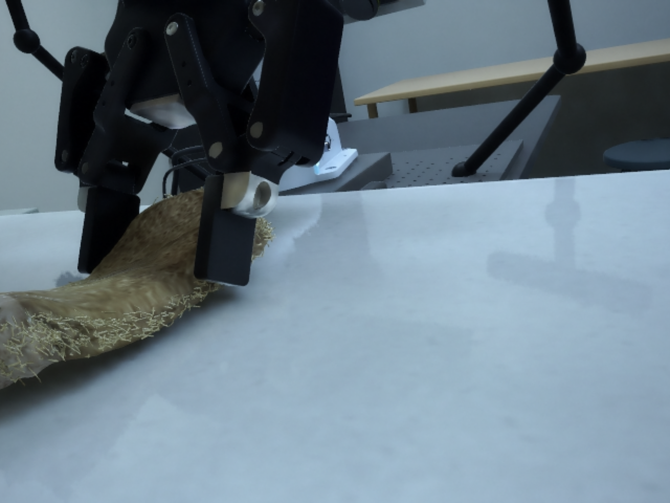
1. I'd like the distance from the camera to pixel (386,147).
1: 77 cm
2: 121 cm
2
2. How far back from the lens is pixel (510,476)?
1: 15 cm
2: 11 cm
2
3. depth from camera for pixel (225,245)
1: 20 cm
2: 7 cm
3: 12 cm
1
